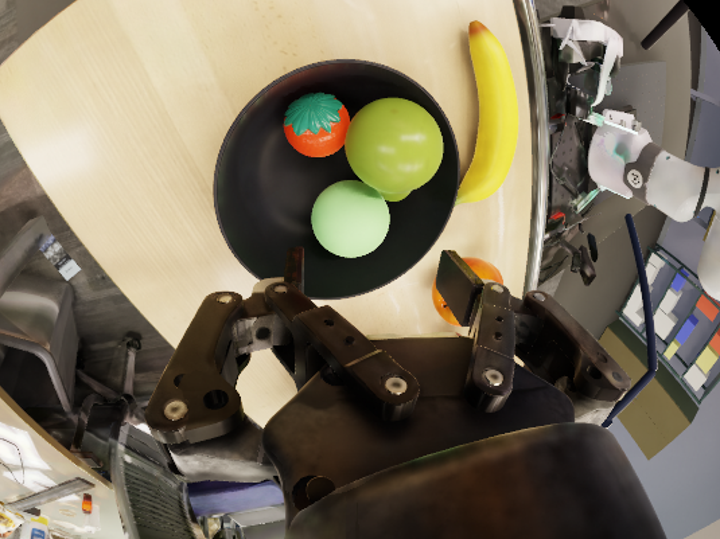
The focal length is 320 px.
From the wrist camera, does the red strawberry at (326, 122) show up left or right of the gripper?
Should be left.

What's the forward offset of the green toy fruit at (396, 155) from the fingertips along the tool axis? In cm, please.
About 3.9 cm, forward only.

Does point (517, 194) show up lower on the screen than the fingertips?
No.

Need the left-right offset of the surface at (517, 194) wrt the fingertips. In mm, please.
Just about 212 mm right.

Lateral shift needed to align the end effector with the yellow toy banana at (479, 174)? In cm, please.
From here, 12.7 cm right.

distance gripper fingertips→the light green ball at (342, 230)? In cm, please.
Approximately 6.3 cm.

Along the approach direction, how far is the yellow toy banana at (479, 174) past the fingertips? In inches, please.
The yellow toy banana at (479, 174): 4.9 in.

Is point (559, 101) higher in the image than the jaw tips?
Yes.

